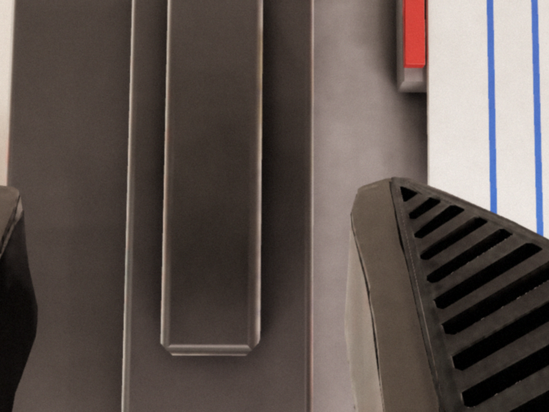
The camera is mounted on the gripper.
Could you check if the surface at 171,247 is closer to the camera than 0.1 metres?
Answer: nope
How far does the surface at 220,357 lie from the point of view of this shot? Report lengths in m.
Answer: 0.164
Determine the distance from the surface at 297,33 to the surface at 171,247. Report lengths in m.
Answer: 0.054
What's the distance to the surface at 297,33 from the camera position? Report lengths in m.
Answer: 0.171
